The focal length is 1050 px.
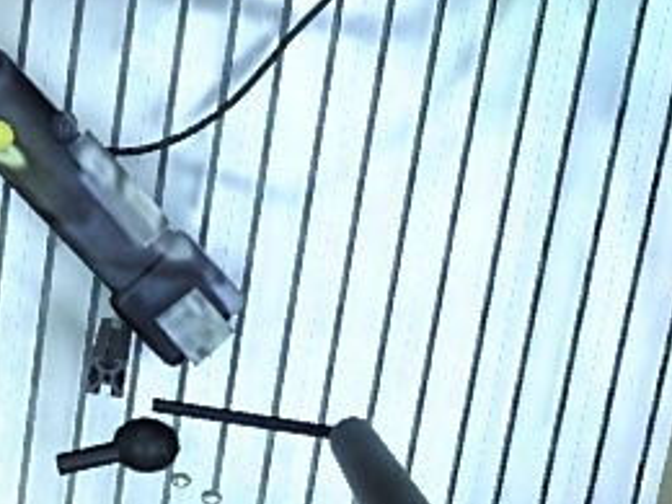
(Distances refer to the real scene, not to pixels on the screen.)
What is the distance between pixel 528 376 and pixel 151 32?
0.317 meters

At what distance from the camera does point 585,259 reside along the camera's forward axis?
68.1cm

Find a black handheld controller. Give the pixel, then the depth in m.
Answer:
[71, 187], 0.585 m

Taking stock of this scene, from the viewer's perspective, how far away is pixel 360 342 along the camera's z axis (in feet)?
2.176

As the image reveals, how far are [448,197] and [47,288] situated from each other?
25.2cm

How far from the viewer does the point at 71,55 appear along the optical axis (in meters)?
0.617

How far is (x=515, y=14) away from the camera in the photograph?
2.143ft

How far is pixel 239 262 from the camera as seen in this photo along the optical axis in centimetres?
64.4

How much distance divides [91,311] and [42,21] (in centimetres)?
17.5

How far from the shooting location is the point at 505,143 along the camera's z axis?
663 mm

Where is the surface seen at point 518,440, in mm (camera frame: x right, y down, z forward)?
(114, 121, 689)

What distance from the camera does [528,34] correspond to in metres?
0.656

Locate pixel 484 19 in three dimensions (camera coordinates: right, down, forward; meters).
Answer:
(0.086, -0.138, 0.650)

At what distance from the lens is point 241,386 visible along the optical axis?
654 mm
